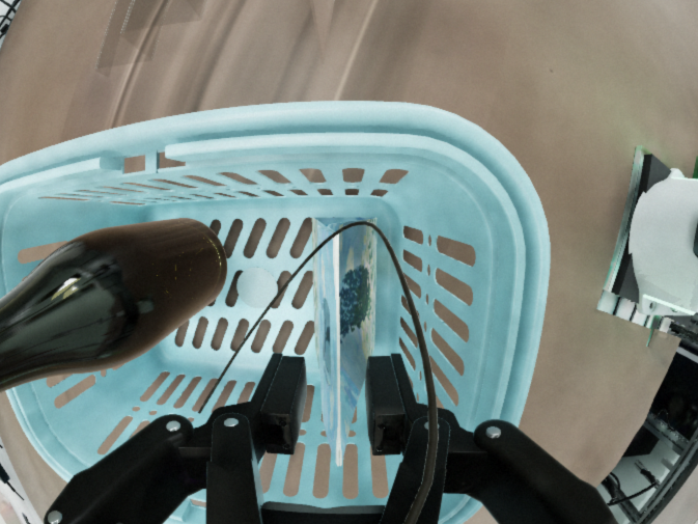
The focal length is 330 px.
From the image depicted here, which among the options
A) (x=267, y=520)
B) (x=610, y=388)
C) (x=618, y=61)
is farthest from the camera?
(x=610, y=388)

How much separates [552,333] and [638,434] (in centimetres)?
129.4

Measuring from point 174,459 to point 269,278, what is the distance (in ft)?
0.710

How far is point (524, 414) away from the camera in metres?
0.321

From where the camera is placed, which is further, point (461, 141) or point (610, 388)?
point (610, 388)

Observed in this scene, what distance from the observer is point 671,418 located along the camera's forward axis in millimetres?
637

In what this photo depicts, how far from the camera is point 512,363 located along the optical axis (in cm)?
12.1

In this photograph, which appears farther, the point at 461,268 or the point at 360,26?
the point at 360,26

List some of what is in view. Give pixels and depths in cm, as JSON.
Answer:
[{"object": "dark wine bottle", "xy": [122, 287], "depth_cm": 14.1}]

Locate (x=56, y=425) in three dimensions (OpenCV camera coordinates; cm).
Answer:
(-22.2, 12.4, 15.3)

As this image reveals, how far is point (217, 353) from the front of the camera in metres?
0.302

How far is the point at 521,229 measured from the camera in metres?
0.106

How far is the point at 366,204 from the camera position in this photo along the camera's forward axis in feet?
0.904

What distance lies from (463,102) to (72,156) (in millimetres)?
295

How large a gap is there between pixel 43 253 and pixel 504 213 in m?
0.485

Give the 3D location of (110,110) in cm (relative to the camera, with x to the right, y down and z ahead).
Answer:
(-25.9, -16.4, 26.1)

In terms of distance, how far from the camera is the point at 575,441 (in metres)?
0.334

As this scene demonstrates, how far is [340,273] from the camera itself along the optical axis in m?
0.218
